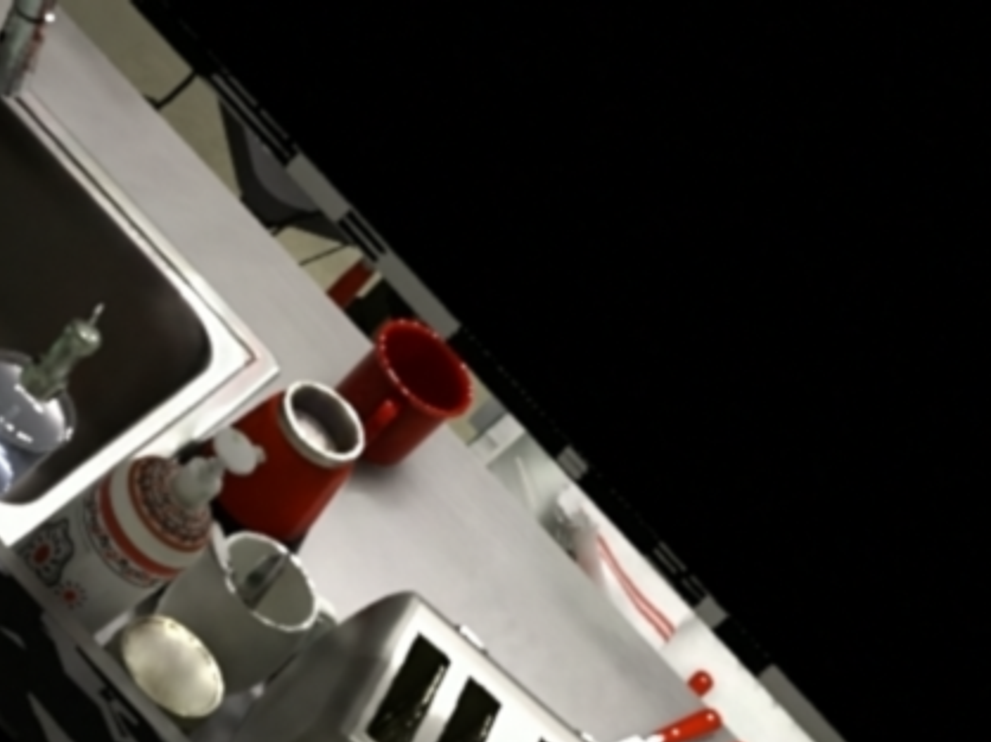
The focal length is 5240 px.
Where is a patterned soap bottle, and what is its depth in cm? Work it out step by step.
Location: (145, 520)
Edge pixels: (115, 469), (187, 567)
Apparent span = sqrt((187 - 115)^2 + (567 - 469)^2) = 122 px
Real span: about 8.5 cm
Distance from the camera = focal length * real span / apparent span = 5240 * 8.5 / 122 = 365.1 cm
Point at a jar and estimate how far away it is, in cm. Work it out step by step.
Location: (183, 681)
Edge pixels: (129, 621), (213, 711)
Apparent span = sqrt((213 - 129)^2 + (711 - 621)^2) = 123 px
Real span: about 8.7 cm
Distance from the camera = focal length * real span / apparent span = 5240 * 8.7 / 123 = 370.6 cm
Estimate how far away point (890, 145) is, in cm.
320.1
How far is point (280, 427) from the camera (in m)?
3.928
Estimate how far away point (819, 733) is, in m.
3.425
